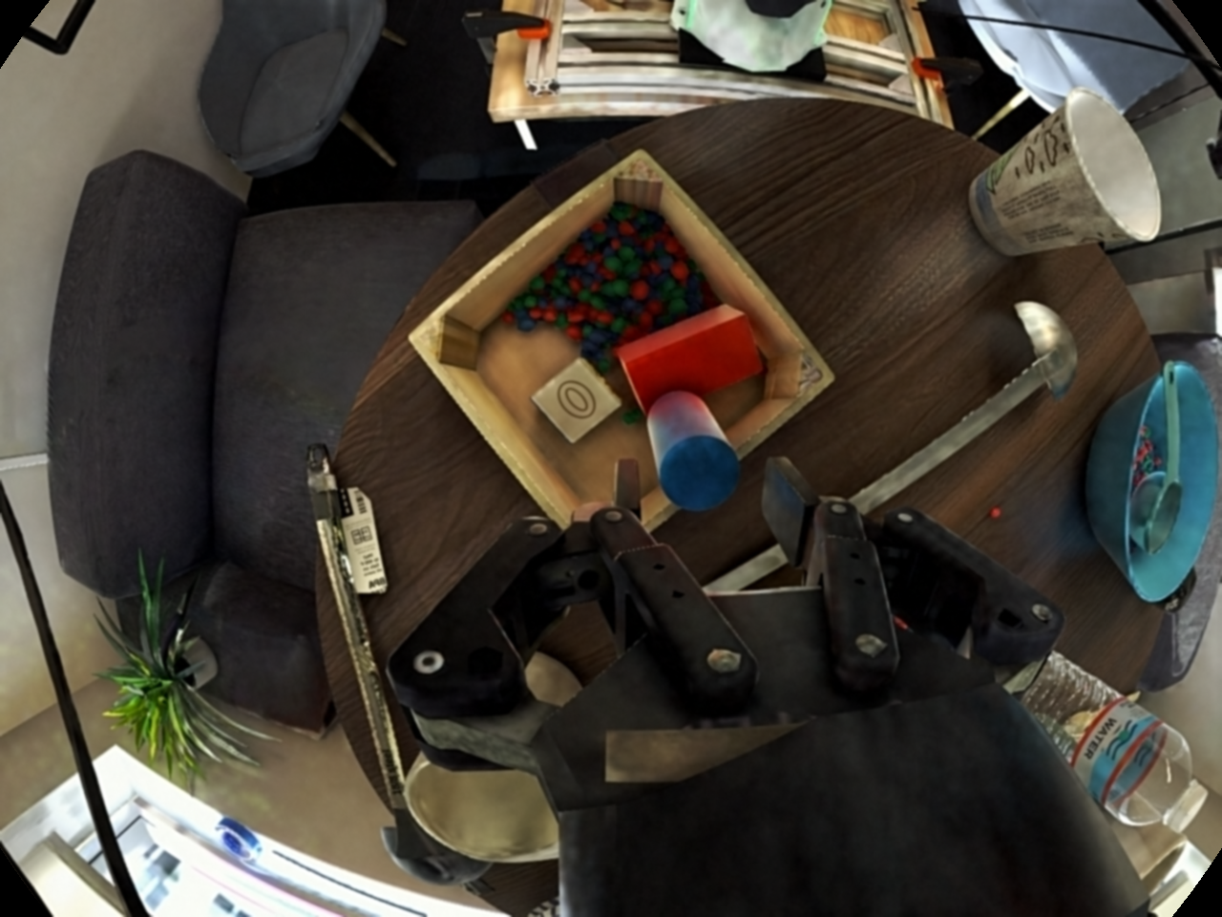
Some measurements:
Confirm or deny: the blue cylinder block located at <689, 437> is wider than 1.6cm. Answer yes or no.
=> Yes.
Tell me the distance from the camera to the pebbles located at <630, 218>. (in cm)
=> About 22cm.
Checking: how far is the potted plant from my camera right now, in cm?
=> About 70cm.
For this image, determine the depth of the gray chair located at <263, 95>. (in cm)
=> About 87cm.
